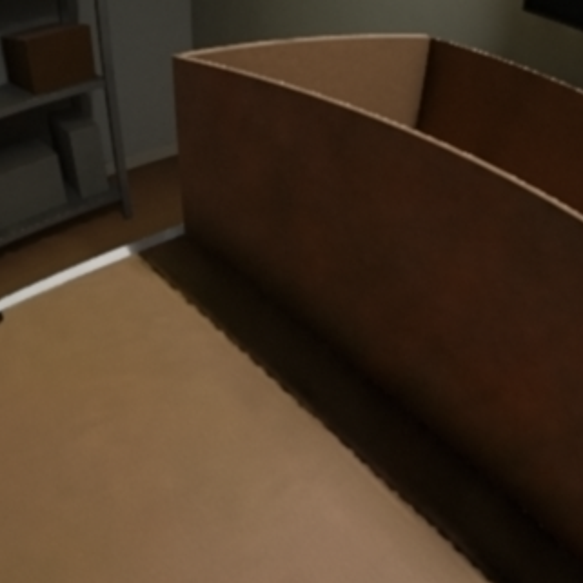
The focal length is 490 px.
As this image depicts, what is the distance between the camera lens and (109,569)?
0.126 meters

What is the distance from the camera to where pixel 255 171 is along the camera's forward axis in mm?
201

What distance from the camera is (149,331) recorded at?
0.210 meters

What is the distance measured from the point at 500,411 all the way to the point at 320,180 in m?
0.102

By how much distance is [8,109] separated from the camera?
1.201m

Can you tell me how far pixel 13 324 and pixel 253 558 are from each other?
0.157m

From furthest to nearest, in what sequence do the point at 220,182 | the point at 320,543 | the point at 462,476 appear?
the point at 220,182 > the point at 462,476 > the point at 320,543

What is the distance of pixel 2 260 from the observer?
1.480 meters

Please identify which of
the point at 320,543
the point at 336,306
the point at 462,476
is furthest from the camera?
the point at 336,306

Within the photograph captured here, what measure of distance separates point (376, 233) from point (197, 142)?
0.356 feet

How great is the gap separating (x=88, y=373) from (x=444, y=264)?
14.5 centimetres

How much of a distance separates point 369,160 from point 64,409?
0.146m

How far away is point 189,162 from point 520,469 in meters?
0.202

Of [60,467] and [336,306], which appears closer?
[60,467]

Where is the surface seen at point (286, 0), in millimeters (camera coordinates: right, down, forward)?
(4, -963, 1419)

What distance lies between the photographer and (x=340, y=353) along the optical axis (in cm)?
20.7

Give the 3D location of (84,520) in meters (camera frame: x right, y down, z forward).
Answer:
(-0.069, 0.075, 0.138)

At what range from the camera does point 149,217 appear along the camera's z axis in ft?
5.620

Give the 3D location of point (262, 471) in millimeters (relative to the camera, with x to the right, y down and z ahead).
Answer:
(-10, 62, 161)

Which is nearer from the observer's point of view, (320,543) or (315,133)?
(320,543)

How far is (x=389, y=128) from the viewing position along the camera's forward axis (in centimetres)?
14.2

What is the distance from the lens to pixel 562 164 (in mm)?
291
